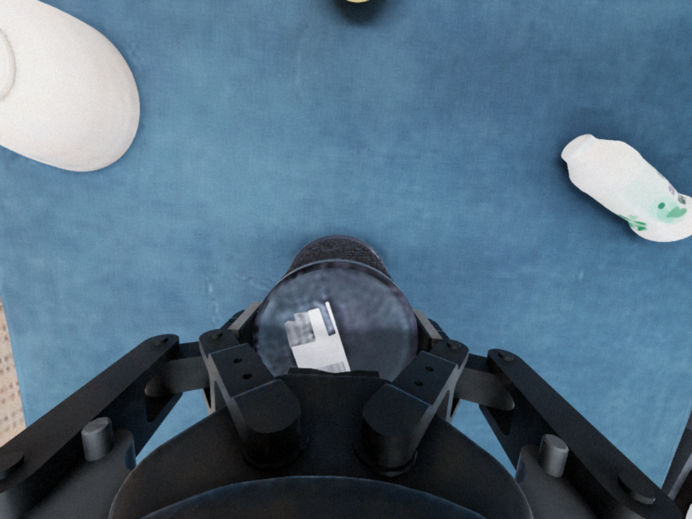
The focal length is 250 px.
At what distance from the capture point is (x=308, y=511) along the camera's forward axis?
2.2 centimetres

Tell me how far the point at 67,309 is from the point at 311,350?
0.279 metres

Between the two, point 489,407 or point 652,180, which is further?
point 652,180

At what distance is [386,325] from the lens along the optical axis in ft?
0.398

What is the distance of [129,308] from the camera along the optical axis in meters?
0.240

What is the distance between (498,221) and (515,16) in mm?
161

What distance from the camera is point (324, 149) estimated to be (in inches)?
8.44

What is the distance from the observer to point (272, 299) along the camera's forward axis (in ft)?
0.386

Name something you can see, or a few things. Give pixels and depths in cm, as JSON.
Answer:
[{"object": "white bottle", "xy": [609, 184], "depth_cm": 19.0}]

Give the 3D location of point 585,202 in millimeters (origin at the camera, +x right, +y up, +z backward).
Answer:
(217, 52, -224)

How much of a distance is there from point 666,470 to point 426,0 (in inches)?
21.30

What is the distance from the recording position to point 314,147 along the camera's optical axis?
0.214 m

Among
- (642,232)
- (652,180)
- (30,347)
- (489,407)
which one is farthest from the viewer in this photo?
(30,347)

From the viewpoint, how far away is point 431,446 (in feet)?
0.192

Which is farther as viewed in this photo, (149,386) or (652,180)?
(652,180)

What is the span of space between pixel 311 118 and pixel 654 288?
36.1cm

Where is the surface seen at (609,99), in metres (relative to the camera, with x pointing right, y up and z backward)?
(0.222, 0.135, -0.208)

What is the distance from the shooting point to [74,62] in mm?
167
